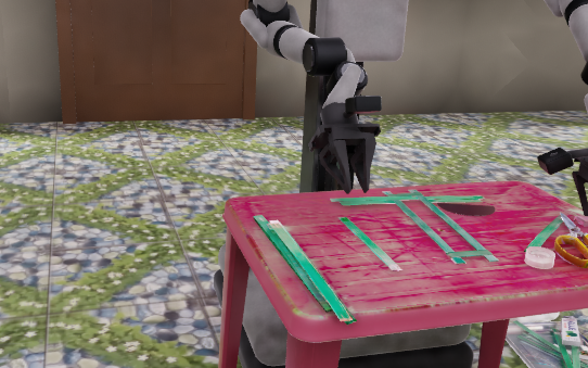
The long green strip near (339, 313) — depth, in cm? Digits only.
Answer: 76.2
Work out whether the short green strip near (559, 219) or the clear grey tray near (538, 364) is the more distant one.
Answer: clear grey tray
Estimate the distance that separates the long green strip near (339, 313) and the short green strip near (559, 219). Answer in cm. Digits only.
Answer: 54.0
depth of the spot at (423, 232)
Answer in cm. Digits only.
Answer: 103.7
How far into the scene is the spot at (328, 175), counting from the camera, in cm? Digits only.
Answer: 150.6
